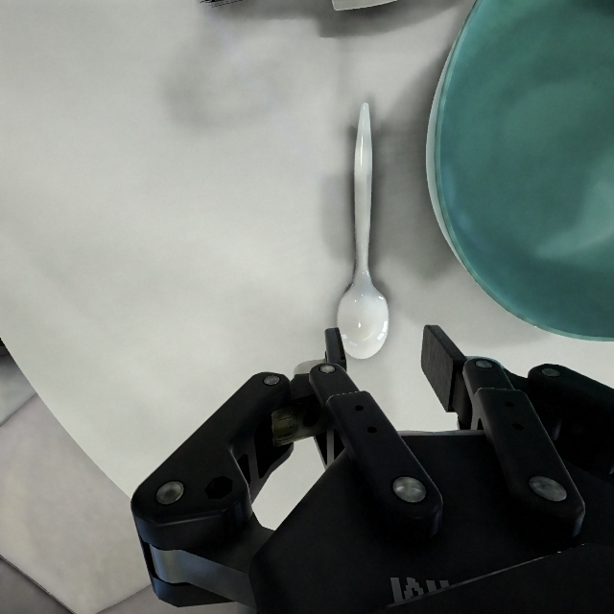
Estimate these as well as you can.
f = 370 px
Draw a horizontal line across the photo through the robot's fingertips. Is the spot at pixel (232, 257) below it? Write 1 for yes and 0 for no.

0

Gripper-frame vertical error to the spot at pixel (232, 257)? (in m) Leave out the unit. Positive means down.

-0.03

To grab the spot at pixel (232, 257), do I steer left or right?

left

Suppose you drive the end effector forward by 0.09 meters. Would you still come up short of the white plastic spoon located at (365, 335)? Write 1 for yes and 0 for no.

0

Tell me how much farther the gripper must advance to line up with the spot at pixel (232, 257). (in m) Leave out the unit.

0.06

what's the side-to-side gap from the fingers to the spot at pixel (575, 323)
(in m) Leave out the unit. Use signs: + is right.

+0.09

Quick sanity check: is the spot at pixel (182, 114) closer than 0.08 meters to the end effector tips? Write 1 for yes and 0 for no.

0

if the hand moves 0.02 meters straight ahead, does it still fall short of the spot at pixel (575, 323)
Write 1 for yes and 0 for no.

0

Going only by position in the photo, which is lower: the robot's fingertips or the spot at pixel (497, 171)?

the robot's fingertips

